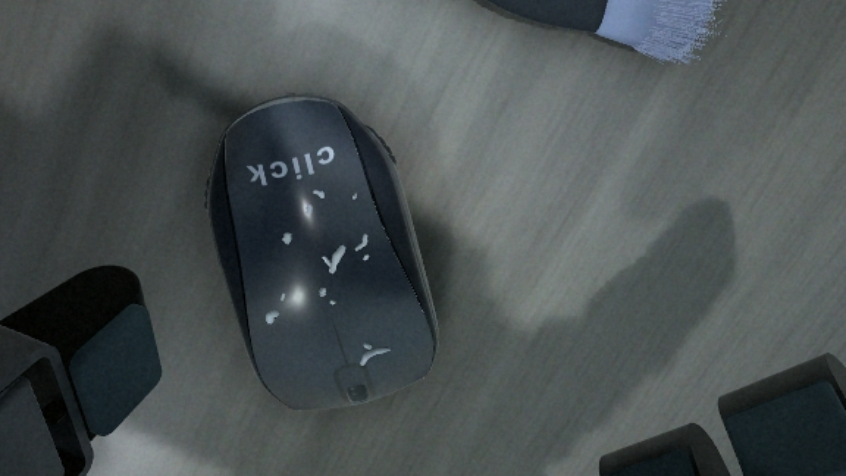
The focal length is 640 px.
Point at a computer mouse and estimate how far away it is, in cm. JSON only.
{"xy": [315, 313], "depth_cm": 16.7}
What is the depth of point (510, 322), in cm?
21.5
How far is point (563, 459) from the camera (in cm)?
23.8
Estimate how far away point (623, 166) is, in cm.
19.9
